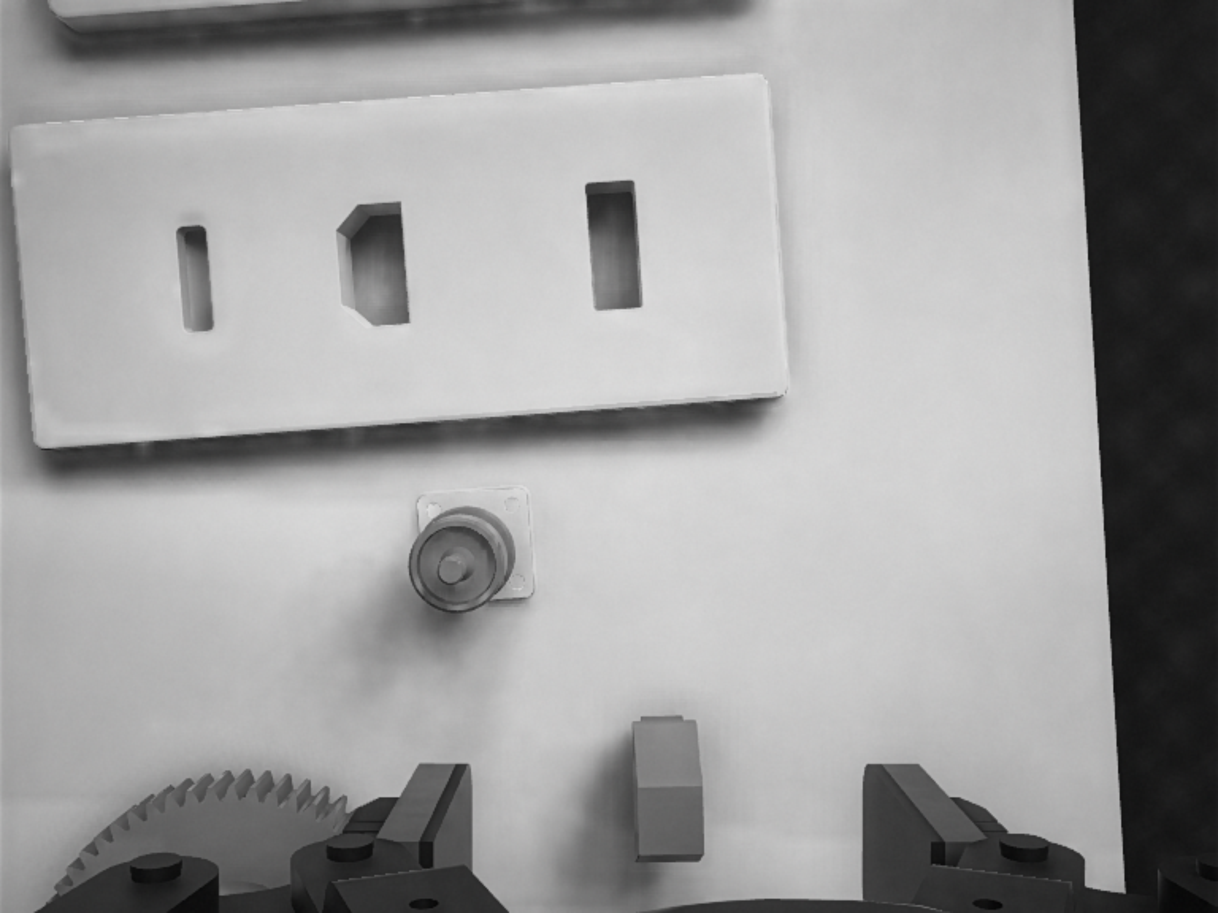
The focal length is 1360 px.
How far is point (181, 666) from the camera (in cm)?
21.8
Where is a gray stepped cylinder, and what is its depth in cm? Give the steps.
Pixel: (476, 539)
Edges: (426, 524), (496, 594)
Size in the image = √((496 − 426)² + (594 − 524)²) = 99 px
Physical size ≈ 1.4 cm
Depth = focal length × physical size / size in the image = 1360 × 1.4 / 99 = 19.2 cm
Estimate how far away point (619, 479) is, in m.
0.22
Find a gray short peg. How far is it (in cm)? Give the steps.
Pixel: (670, 813)
Edges: (633, 789), (702, 788)
Size in the image = √((702 − 633)² + (789 − 788)²) = 69 px
Physical size ≈ 1.0 cm
Depth = focal length × physical size / size in the image = 1360 × 1.0 / 69 = 19.7 cm
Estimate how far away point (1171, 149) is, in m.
0.22
